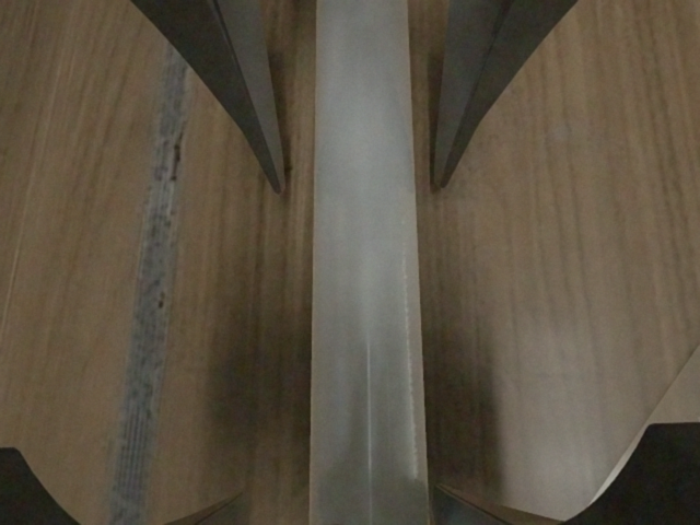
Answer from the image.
camera-to-point (617, 136) distance (centimeters) ... 18
distance to point (144, 407) minus distance to point (586, 208) (centimeters) ... 3
point (248, 222) distance from viewpoint (centimeters) ... 21
farther from viewpoint point (674, 348) vs point (301, 38) ... point (301, 38)
point (331, 289) distance from lens (centimeters) ... 15
